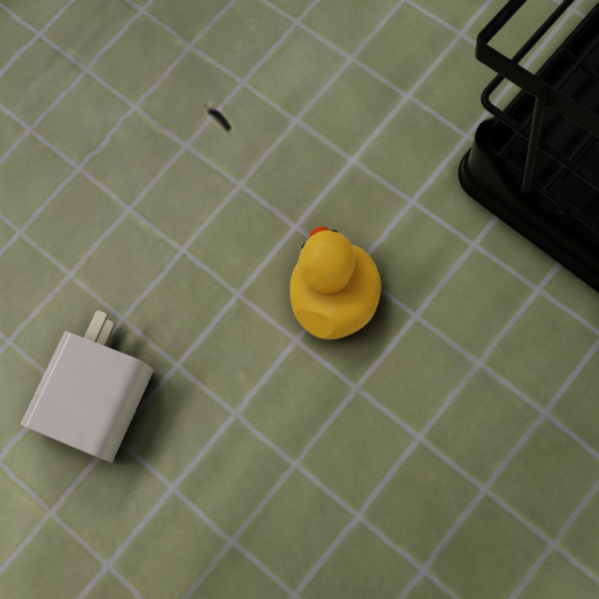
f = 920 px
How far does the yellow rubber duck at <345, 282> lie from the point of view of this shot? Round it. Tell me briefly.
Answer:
Around 44 centimetres.
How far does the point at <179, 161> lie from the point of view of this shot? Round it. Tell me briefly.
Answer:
Around 51 centimetres.
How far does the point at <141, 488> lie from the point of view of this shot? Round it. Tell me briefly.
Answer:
Around 46 centimetres.
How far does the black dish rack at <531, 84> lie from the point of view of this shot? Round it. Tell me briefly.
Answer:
Around 36 centimetres.
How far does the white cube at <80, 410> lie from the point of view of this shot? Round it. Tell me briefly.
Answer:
Around 44 centimetres.
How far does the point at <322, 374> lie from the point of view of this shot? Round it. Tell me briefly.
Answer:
Around 46 centimetres.
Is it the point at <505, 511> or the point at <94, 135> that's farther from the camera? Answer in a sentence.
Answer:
The more distant is the point at <94, 135>.
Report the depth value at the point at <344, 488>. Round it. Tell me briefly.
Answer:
About 45 centimetres from the camera.
